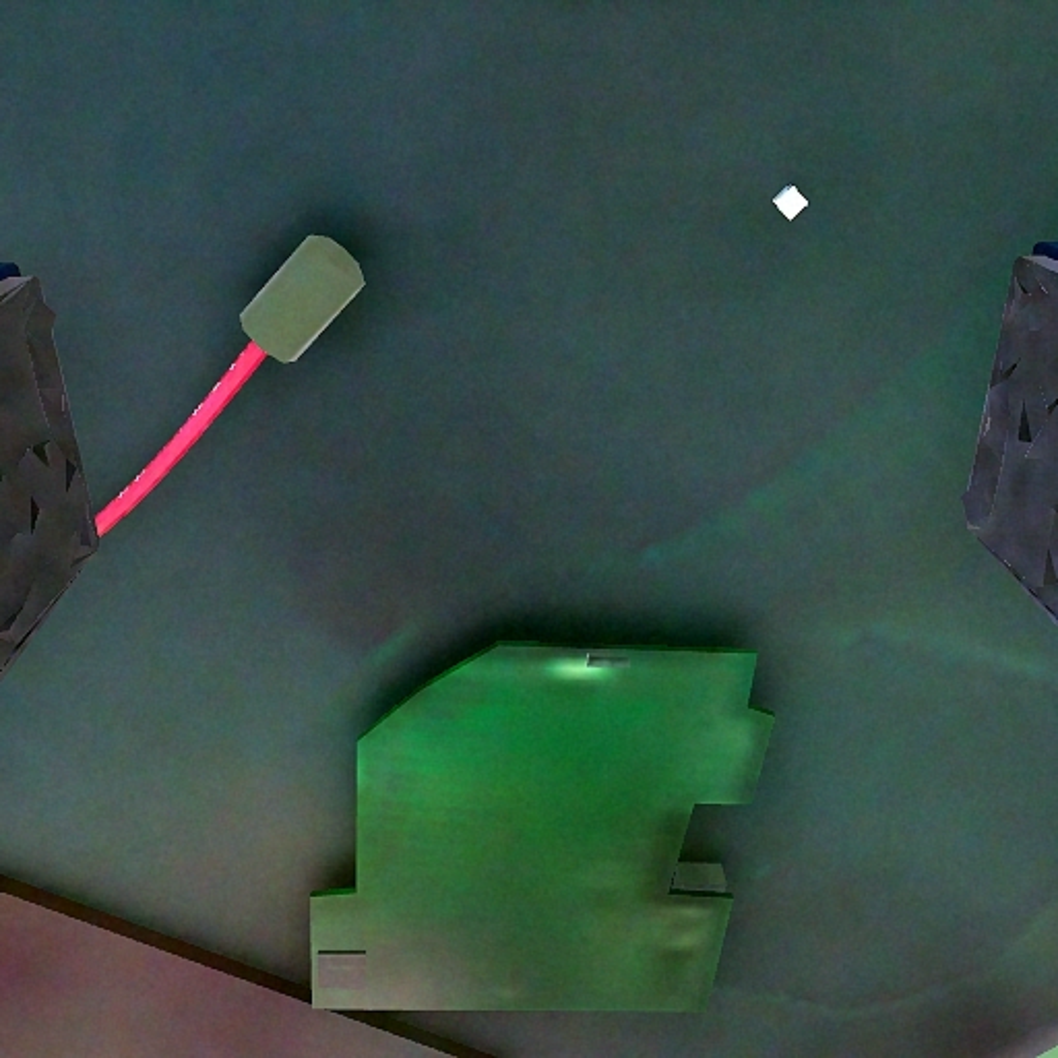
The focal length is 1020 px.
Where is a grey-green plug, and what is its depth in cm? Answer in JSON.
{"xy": [308, 308], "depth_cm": 11.3}
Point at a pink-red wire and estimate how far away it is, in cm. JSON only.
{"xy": [160, 461], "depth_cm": 12.8}
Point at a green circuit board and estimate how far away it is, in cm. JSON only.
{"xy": [482, 806], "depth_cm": 15.6}
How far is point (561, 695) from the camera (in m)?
0.145
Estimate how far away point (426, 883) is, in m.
0.164
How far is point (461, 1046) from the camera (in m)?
0.195
